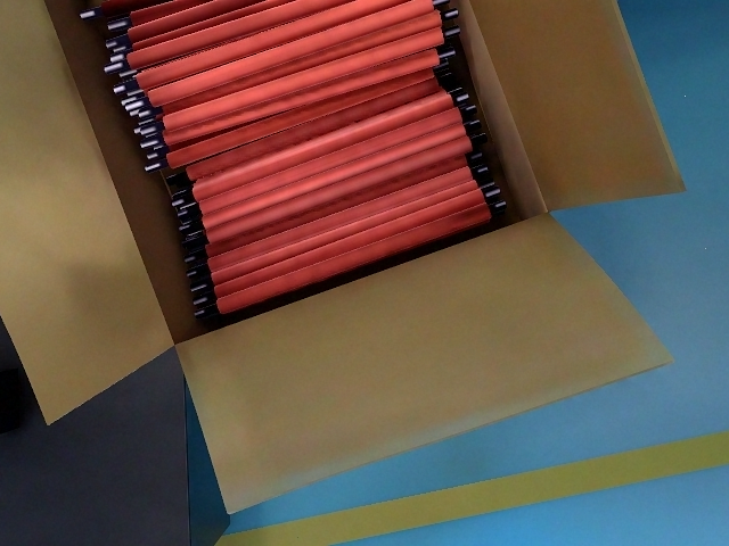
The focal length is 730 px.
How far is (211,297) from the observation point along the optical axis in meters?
0.601

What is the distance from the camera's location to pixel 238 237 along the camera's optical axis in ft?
2.019

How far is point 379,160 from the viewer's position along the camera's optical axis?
604 mm

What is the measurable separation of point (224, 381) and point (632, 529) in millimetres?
918

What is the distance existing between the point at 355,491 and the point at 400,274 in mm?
777

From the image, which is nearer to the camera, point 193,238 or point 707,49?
point 193,238

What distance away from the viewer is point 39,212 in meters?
0.520

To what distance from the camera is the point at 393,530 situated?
1191 millimetres

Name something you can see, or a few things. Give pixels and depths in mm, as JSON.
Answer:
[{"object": "red rod", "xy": [300, 246], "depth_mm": 601}, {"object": "red roller", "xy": [415, 127], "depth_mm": 604}]

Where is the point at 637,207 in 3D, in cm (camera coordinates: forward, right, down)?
(117.9, 43.8, -10.5)

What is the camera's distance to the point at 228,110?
582 millimetres

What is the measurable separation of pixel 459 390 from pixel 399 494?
31.54 inches

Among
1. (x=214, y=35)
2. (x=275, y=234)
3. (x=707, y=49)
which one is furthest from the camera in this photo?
(x=707, y=49)

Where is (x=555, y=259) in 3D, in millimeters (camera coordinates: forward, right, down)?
(484, 126, -9)

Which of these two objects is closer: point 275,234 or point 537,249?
point 537,249

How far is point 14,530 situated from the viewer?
97.0 centimetres

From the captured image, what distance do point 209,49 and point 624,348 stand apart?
1.269ft

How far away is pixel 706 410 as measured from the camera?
1166 mm
